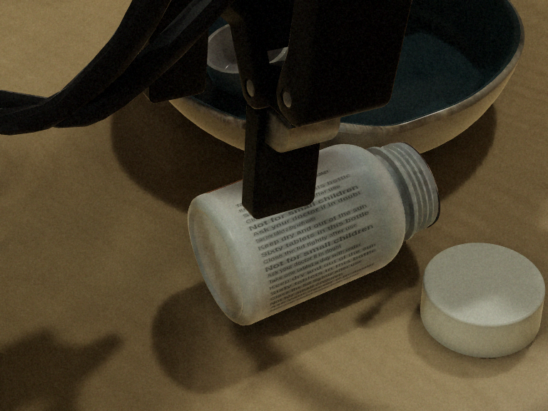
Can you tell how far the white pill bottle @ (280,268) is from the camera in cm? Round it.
35 cm, roughly.
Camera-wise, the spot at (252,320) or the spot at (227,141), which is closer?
The spot at (252,320) is the nearer one.
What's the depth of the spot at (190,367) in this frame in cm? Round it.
Roughly 36 cm from the viewpoint.
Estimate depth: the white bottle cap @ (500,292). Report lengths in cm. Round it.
Approximately 36 cm.
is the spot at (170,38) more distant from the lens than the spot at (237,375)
No.
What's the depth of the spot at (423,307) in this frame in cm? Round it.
37 cm from the camera.
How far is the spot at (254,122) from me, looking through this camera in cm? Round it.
28 cm from the camera.
